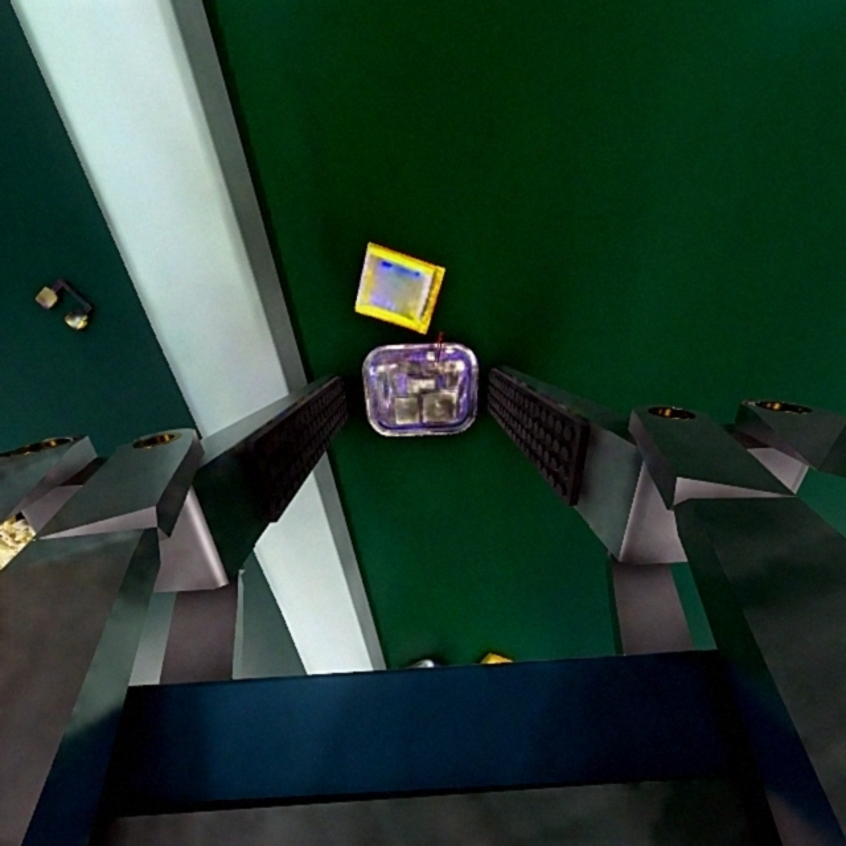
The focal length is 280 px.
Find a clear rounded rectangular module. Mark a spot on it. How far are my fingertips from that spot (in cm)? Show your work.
Where the fingertips would meet: at (416, 390), depth: about 13.3 cm
Clear rounded rectangular module: at (422, 377), depth: about 12.4 cm
Ahead = object depth - fingertip depth = 12.4 - 13.3 = -0.9 cm
Right of the fingertips: about 0.2 cm
Down from the fingertips: about -0.5 cm
Straight-line distance = sqrt(ahead^2 + right^2 + down^2) = sqrt((-0.9)^2 + 0.2^2 + (-0.5)^2) = 1.0 cm
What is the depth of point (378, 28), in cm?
9.2
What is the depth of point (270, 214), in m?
0.108
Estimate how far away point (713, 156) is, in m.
0.106
